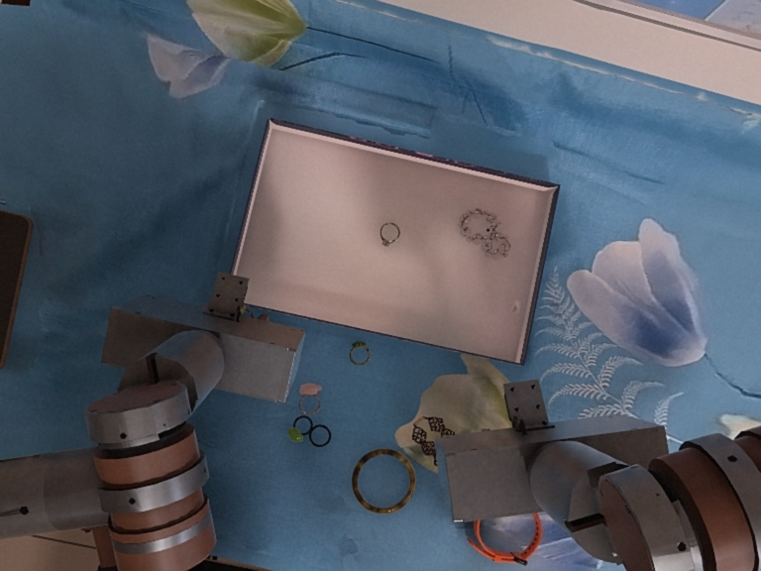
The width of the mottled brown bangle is 63 mm.
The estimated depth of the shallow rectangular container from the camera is 718 mm.
